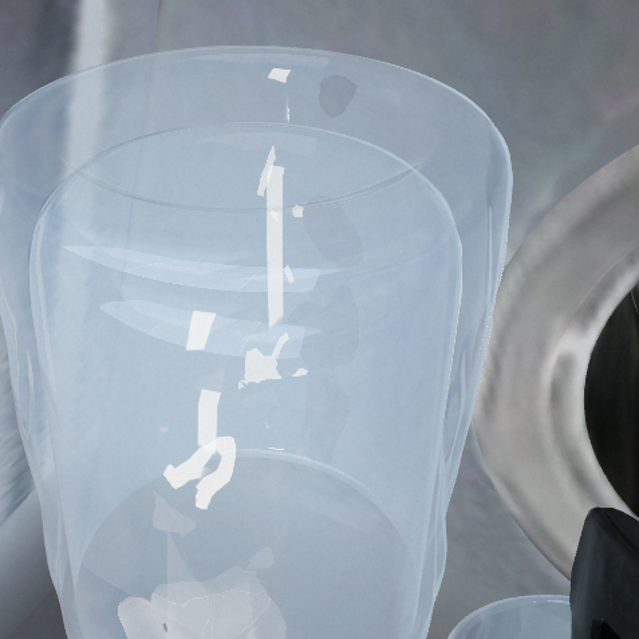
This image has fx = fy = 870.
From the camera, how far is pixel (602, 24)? 12.0 cm
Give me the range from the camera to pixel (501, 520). 17.4 cm
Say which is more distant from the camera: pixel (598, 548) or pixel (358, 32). pixel (358, 32)
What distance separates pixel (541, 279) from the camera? 14.3 cm
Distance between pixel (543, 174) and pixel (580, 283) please 1.9 cm
